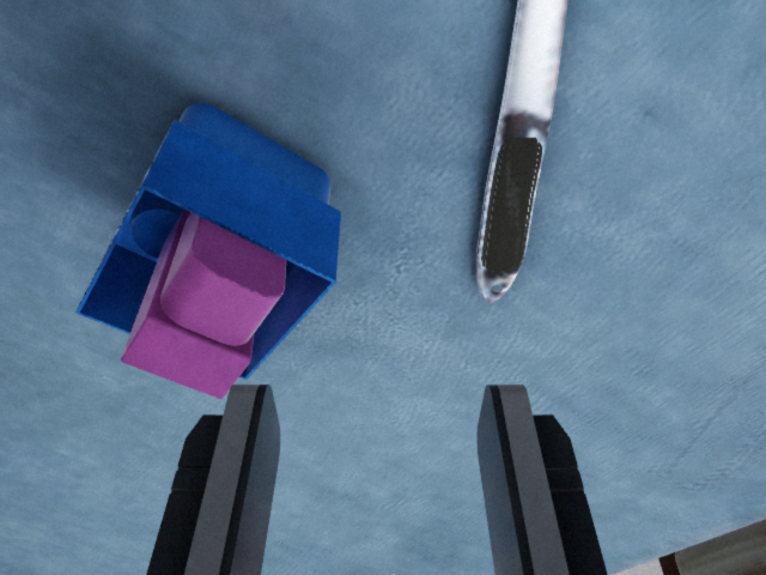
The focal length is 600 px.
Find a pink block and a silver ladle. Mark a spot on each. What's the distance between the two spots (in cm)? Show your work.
Pink block: at (193, 310), depth ~ 16.1 cm
Silver ladle: at (540, 32), depth ~ 17.9 cm
Offset across the image ~ 12.8 cm
Depth offset = 17.9 - 16.1 = 1.8 cm
Total distance = sqrt(offset across the image**2 + depth offset**2) = sqrt(12.8**2 + 1.8**2) = 12.9 cm
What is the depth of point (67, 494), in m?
0.407
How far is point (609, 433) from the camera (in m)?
0.352
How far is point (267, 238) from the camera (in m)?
0.178
